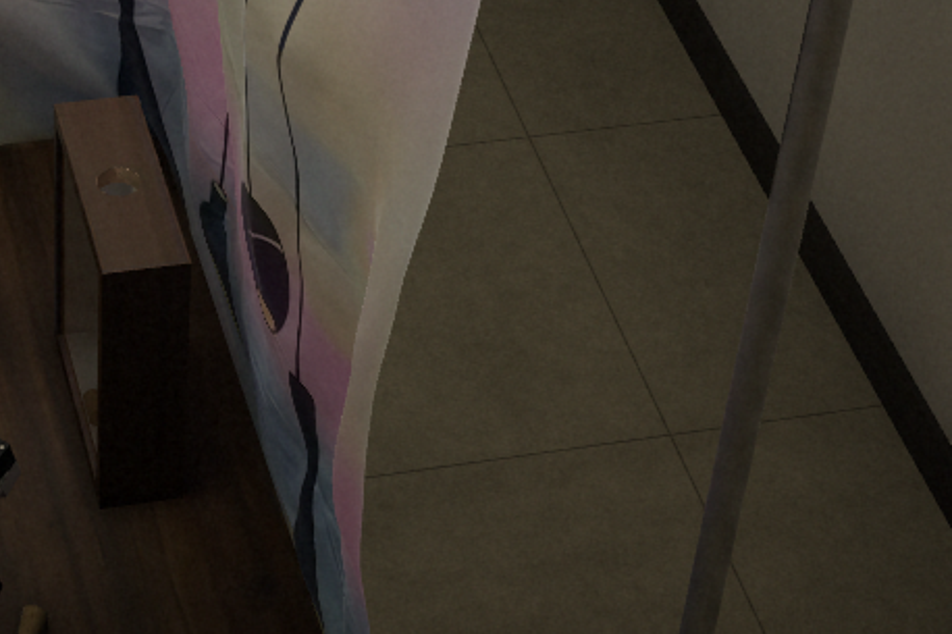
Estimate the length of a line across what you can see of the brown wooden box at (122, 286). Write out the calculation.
Physical size ≈ 35.2 cm
Endpoints: (122, 96), (122, 507)
Size in the image = 507 - 96 = 411 px
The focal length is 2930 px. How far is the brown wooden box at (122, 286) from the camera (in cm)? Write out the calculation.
Distance from the camera = focal length × physical size / size in the image = 2930 × 35.2 / 411 = 250.9 cm
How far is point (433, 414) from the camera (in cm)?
368.1
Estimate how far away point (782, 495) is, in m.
3.605
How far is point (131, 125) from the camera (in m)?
2.482
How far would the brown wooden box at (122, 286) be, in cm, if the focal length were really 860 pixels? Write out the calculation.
Distance from the camera = focal length × physical size / size in the image = 860 × 35.2 / 411 = 73.7 cm
